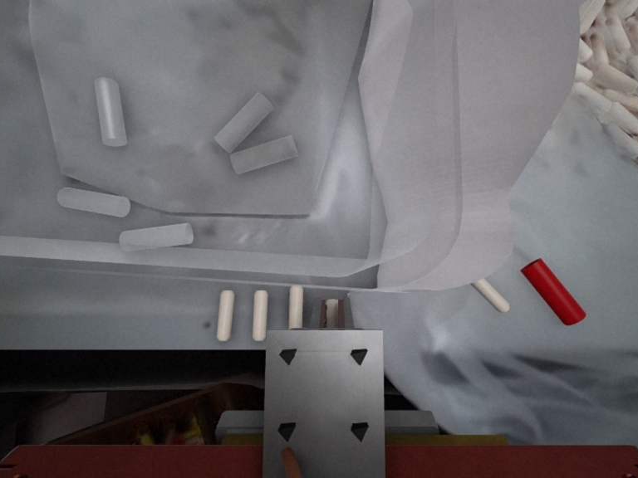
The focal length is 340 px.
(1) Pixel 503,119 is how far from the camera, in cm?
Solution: 12.5 centimetres
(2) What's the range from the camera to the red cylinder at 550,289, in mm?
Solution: 214 millimetres
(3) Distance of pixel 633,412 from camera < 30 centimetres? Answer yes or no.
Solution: yes
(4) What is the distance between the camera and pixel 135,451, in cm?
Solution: 8.9 centimetres
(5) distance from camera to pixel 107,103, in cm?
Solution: 24.0 centimetres
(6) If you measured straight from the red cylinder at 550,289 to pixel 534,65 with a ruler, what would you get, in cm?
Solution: 15.8 centimetres
